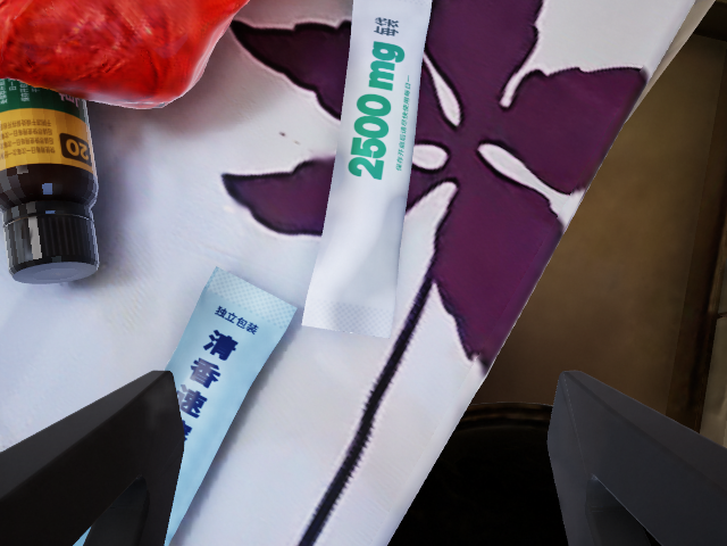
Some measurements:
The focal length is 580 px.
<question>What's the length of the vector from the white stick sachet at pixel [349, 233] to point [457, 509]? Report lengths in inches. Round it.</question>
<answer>Around 16 in.</answer>
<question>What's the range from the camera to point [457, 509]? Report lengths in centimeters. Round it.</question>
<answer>Around 50 cm.</answer>
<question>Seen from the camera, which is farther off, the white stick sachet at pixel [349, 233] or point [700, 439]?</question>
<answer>The white stick sachet at pixel [349, 233].</answer>
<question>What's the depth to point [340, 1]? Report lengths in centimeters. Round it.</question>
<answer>Around 17 cm.</answer>
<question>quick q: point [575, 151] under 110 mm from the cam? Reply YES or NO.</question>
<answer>NO.</answer>
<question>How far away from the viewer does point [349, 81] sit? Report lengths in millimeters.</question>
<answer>Around 161 mm.</answer>
